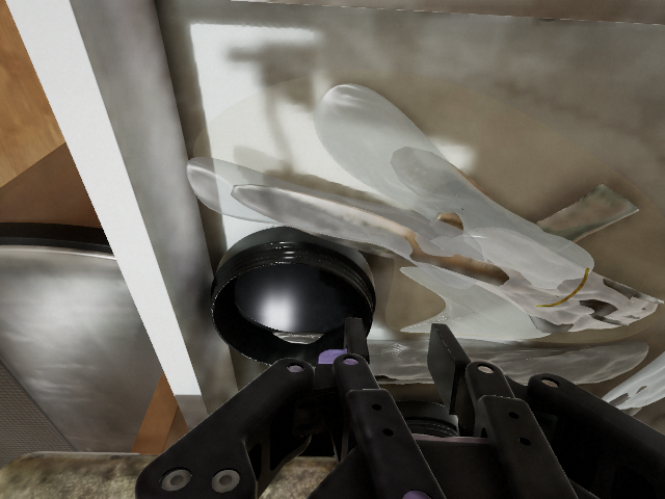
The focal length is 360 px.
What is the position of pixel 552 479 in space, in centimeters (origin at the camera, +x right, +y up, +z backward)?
(4.4, -4.6, -7.3)

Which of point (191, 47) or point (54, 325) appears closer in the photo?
point (191, 47)

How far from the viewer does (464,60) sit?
0.479 ft

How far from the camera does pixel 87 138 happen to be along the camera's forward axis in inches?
4.42

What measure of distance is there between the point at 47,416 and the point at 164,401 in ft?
1.361

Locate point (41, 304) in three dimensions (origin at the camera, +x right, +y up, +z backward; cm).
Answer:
(-28.2, -5.3, -35.1)

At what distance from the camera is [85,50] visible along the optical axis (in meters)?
0.097

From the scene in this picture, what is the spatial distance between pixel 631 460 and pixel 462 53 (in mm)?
143

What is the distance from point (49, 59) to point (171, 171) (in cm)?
5.9

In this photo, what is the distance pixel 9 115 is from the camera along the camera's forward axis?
878 mm

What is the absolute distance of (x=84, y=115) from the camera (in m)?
0.108

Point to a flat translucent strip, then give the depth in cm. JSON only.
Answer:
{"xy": [600, 208], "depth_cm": 17.4}

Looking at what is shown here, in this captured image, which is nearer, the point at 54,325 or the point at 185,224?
the point at 185,224

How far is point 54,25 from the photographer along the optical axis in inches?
3.68

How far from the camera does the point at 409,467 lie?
0.073 meters

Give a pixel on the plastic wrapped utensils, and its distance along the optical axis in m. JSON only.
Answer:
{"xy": [416, 157], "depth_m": 0.165}

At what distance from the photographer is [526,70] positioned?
14.8 centimetres

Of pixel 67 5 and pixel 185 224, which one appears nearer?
pixel 67 5

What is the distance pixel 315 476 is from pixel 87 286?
0.947 feet
